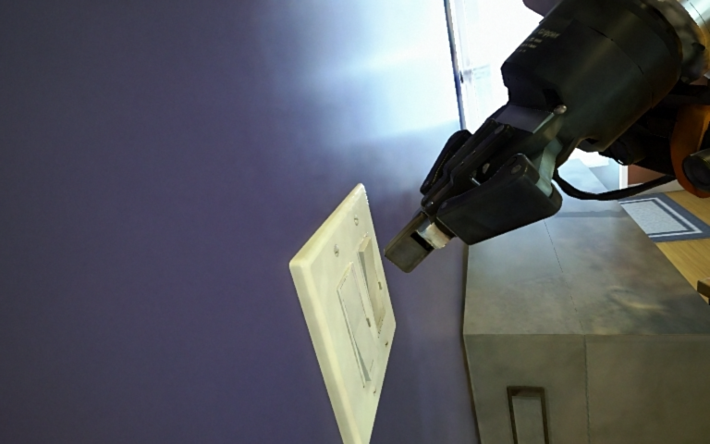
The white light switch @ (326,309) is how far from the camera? about 0.189 m
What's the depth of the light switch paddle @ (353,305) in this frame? about 0.223 m
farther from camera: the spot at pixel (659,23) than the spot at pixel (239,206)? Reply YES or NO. YES
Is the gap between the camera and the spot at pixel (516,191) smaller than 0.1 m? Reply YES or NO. NO
